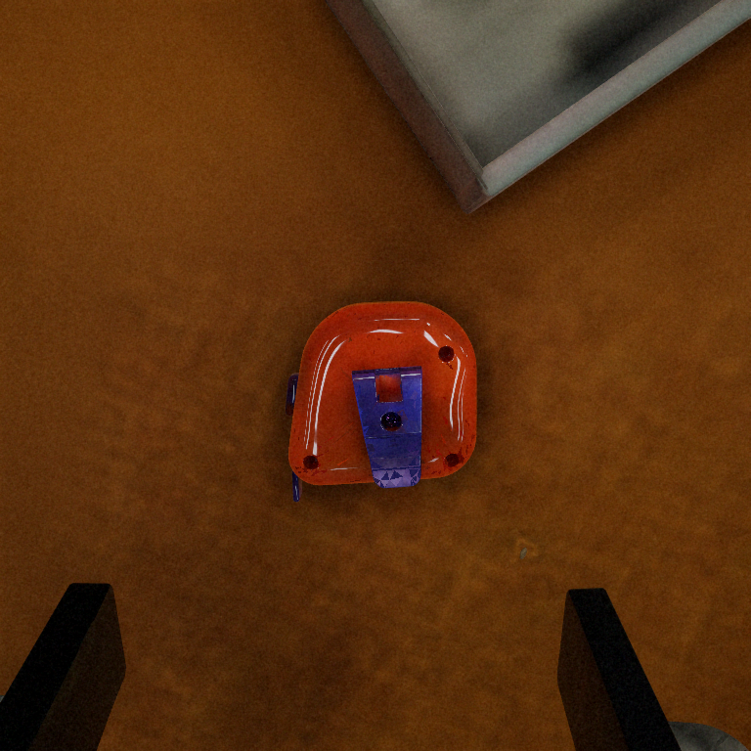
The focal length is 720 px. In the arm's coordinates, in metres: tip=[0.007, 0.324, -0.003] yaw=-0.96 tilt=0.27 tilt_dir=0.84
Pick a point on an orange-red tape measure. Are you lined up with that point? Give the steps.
Orange-red tape measure: at (368, 402)
Going straight down, the gripper lands at: (376, 470)
Offset right in the picture ≈ 0.000 m
Offset up in the picture ≈ 0.029 m
Picture right, in the arm's axes = (cos(yaw), sin(yaw)) = (cos(-0.96), sin(-0.96)) = (0.574, -0.819)
Picture up, in the arm's axes = (-sin(yaw), cos(yaw)) = (0.819, 0.574)
Move = offset right × picture right + offset up × picture up = 0.000 × (0.574, -0.819) + 0.029 × (0.819, 0.574) = (0.024, 0.017) m
Target = tip + move = (0.007, 0.324) + (0.024, 0.017) = (0.031, 0.341) m
Distance to move = √(0.024² + 0.017²) = 0.029 m
Lined up (within 0.02 m)? 0.029 ≥ 0.02, so no
